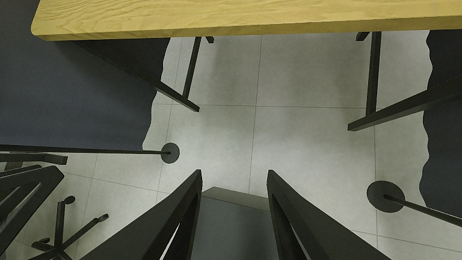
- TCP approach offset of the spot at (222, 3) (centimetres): 22.1
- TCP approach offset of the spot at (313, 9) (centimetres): 17.0
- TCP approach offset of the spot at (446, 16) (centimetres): 12.3
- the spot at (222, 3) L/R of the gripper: left
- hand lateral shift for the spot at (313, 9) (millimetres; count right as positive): +100
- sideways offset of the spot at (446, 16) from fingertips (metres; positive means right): +0.219
